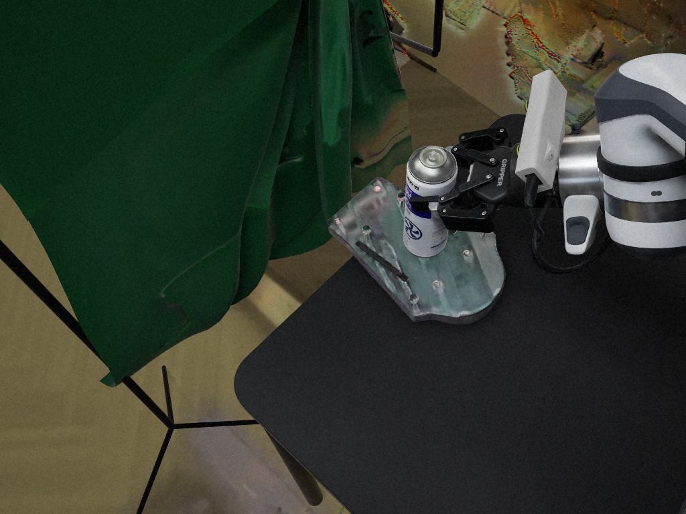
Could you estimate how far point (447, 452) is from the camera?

835 millimeters

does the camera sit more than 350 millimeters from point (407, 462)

yep

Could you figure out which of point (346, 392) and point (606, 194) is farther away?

point (346, 392)

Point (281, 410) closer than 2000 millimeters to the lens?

yep

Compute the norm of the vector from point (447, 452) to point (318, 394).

187 millimeters

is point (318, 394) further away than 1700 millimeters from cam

nope

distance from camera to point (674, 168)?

538 millimeters

